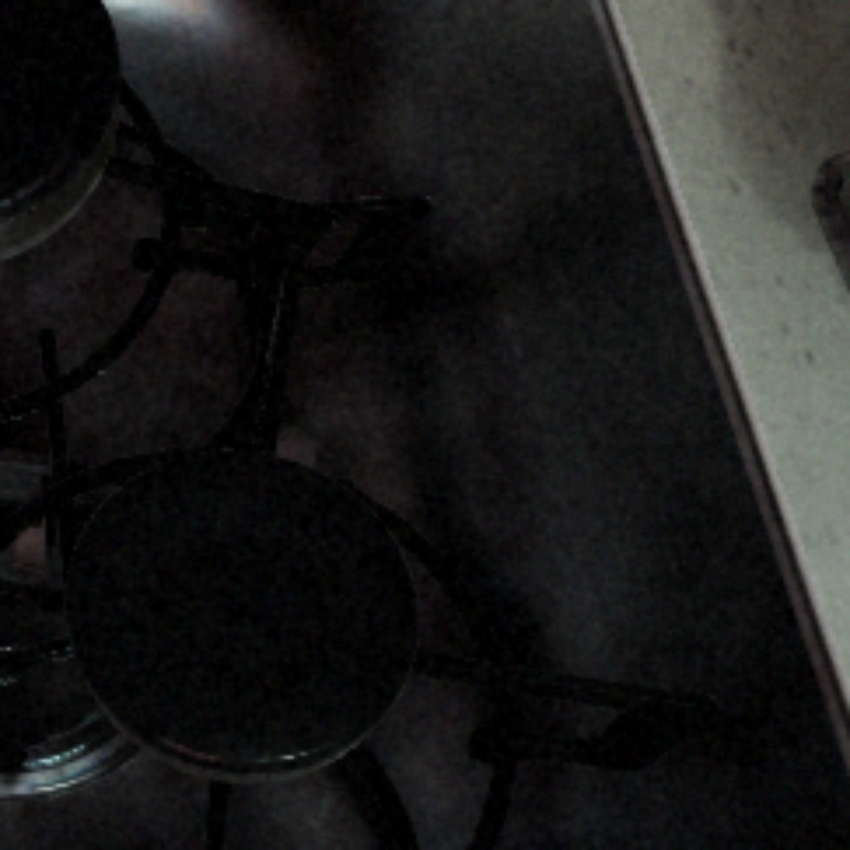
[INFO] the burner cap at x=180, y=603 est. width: 7.5 cm
